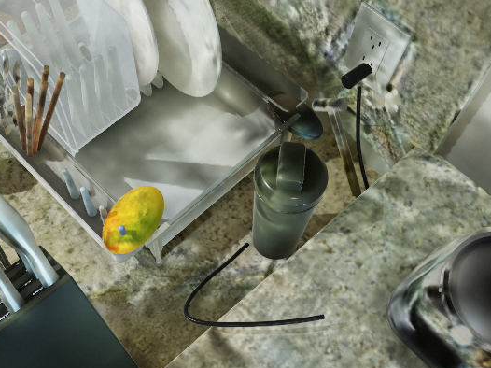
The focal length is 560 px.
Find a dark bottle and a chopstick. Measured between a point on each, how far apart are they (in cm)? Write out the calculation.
Dark bottle: pixel (283, 221), depth ≈ 70.8 cm
Chopstick: pixel (51, 111), depth ≈ 71.7 cm
Gap in the image plane ≈ 32.8 cm
Depth gap = 71.7 − 70.8 = 0.9 cm
Straight-line distance = √(gap in the image plane² + depth gap²) = √(32.8² + 0.9²) = 32.8 cm
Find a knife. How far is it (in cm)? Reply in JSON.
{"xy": [18, 238], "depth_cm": 55.5}
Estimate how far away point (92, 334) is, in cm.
63.1
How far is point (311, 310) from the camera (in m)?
0.685
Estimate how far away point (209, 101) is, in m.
0.947
